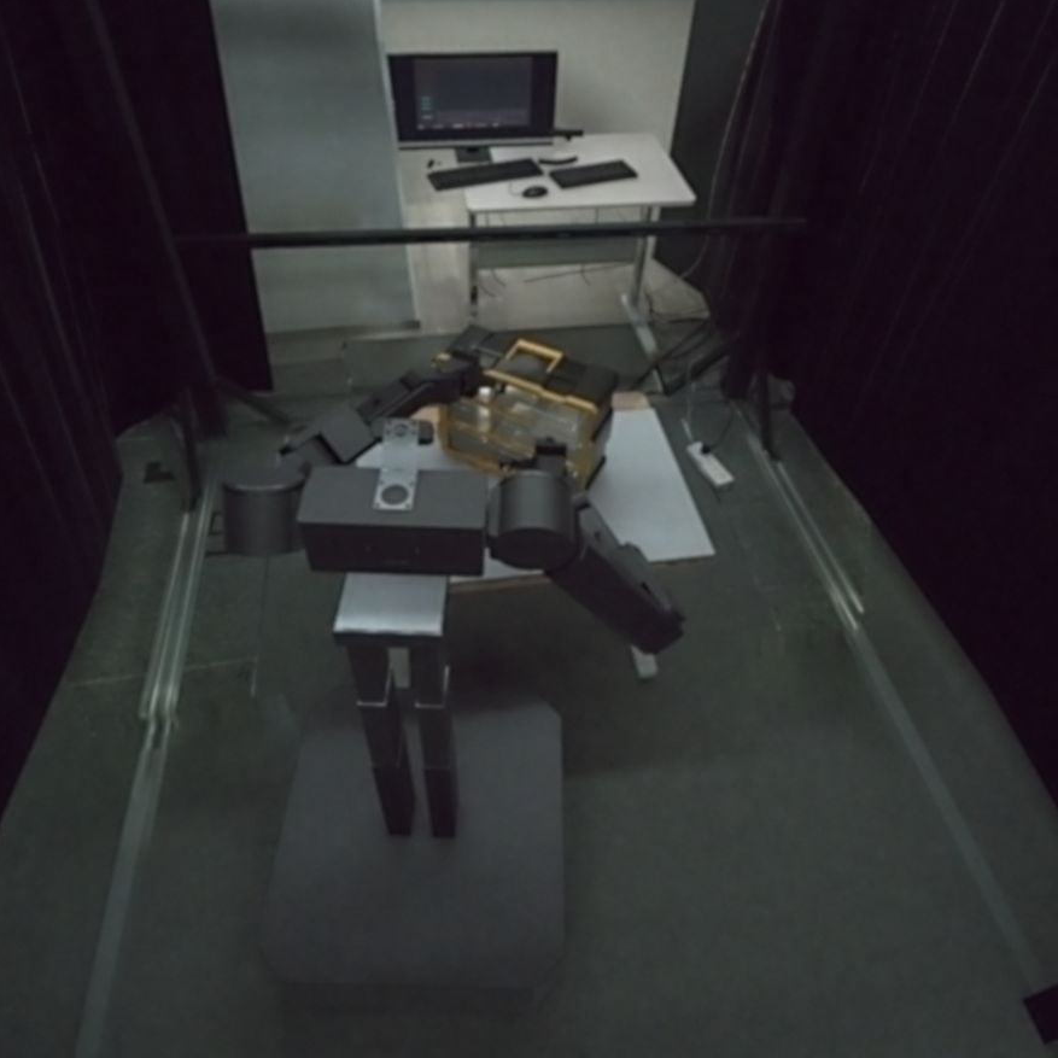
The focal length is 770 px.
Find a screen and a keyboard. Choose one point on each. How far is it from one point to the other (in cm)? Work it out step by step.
Screen: at (437, 87), depth ≈ 276.3 cm
Keyboard: at (623, 170), depth ≈ 285.6 cm
Offset across the image ≈ 73.3 cm
Depth offset = 285.6 - 276.3 = 9.3 cm
Total distance = sqrt(offset across the image^2 + depth offset^2) = sqrt(73.3^2 + 9.3^2) = 73.9 cm
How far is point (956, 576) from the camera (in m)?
2.121
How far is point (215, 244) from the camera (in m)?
2.368
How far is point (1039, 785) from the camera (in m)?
1.997
